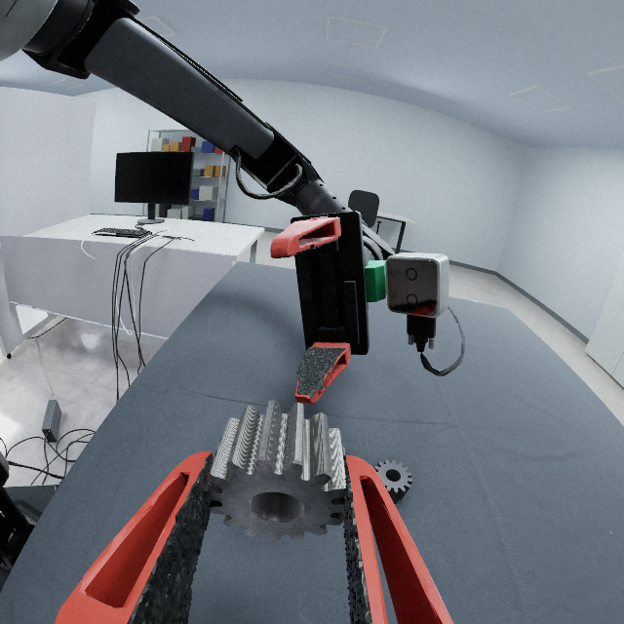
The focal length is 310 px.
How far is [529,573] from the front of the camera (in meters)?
0.166

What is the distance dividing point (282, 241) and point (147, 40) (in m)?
0.335

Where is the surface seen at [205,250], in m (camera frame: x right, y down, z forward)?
(-0.498, -0.289, 1.354)

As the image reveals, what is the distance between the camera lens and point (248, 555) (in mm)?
192

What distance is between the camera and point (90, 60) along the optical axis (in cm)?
19.4

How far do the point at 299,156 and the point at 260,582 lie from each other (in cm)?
54.2

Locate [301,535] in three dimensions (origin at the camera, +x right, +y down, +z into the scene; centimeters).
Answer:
(-0.3, 6.9, 7.8)

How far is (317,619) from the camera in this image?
147 mm

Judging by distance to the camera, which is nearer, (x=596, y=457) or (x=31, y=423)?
(x=596, y=457)

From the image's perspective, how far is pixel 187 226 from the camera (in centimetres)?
178.3

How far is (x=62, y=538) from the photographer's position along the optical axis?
5.79 inches

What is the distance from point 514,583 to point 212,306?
24.89 inches

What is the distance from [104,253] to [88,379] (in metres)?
0.830

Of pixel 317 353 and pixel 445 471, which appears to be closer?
pixel 317 353

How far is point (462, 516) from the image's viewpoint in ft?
0.792

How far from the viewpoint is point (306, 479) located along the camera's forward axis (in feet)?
0.227

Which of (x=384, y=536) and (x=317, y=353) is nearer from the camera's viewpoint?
(x=384, y=536)
